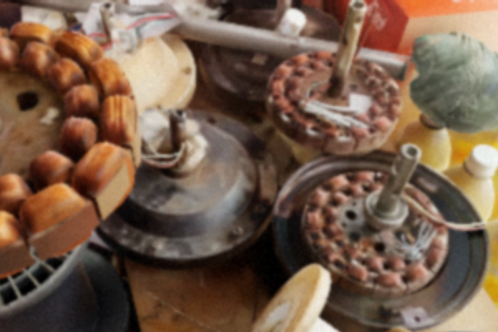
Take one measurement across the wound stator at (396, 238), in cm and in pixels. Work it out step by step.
True size ≈ 12.0 cm
Edges: (338, 176), (433, 278)
Size in the image = √((433 − 338)² + (278 − 176)²) = 139 px
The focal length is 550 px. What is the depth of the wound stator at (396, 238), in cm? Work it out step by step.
Distance = focal length × true size / size in the image = 550 × 12.0 / 139 = 47.5 cm
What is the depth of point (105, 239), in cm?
50.5
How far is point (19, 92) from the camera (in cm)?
23.1
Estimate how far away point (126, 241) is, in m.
0.489
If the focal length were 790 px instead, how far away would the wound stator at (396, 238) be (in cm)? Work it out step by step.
Distance = focal length × true size / size in the image = 790 × 12.0 / 139 = 68.2 cm
